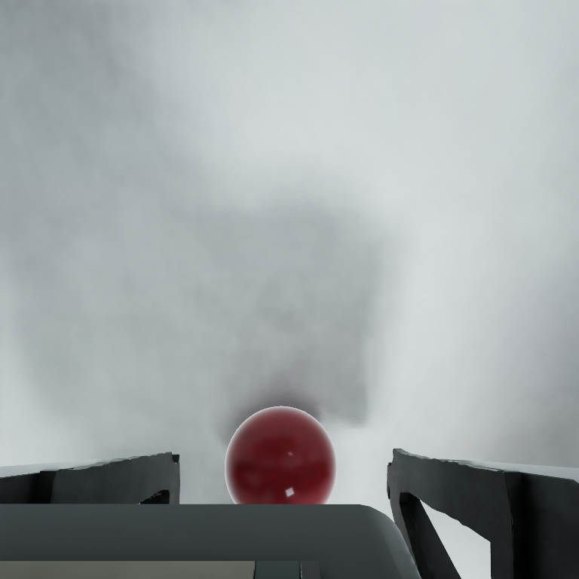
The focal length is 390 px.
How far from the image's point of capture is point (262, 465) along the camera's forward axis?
0.11 meters

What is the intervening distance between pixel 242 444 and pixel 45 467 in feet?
0.20

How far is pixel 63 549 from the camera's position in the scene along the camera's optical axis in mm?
36

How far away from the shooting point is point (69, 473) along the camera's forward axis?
61 millimetres

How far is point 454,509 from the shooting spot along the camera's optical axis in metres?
0.07

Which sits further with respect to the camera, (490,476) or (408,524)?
(408,524)

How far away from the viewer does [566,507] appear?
5.0 centimetres

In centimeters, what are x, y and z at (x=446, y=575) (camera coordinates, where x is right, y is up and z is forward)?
(3.6, -6.6, 9.0)

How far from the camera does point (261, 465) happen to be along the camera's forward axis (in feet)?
0.36

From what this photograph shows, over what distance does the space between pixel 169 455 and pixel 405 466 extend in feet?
0.20

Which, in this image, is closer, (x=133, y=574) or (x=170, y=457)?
(x=133, y=574)

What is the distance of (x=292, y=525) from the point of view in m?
0.04

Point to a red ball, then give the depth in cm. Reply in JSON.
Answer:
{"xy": [288, 456], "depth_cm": 11.0}

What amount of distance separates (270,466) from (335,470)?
2.3 centimetres

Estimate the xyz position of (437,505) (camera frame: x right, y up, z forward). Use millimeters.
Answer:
(30, -44, 79)

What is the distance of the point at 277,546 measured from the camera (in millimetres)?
36

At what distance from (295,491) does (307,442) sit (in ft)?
0.04

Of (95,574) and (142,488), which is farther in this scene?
(142,488)
